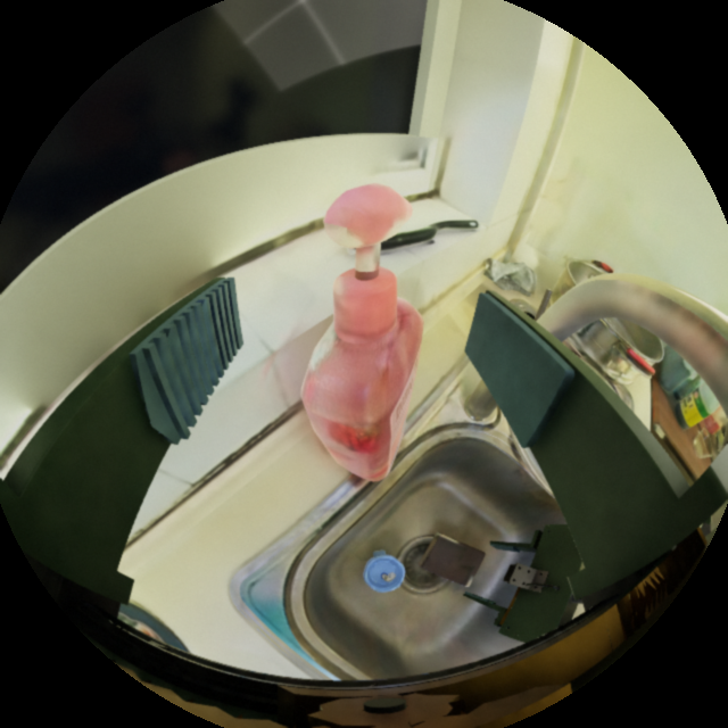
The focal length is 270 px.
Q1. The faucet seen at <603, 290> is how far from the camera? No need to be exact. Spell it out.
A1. twelve centimetres

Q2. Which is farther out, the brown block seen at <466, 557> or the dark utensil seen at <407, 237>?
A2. the brown block

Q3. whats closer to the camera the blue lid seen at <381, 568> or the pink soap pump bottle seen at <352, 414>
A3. the pink soap pump bottle

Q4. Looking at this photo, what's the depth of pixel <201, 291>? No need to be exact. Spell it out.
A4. six centimetres

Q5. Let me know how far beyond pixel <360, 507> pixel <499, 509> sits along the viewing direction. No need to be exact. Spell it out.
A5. ten centimetres

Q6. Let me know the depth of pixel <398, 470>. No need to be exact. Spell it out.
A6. thirty-one centimetres

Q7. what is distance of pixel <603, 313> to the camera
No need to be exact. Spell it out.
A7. thirteen centimetres

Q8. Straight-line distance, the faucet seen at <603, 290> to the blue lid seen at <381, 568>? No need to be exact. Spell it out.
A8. forty-four centimetres

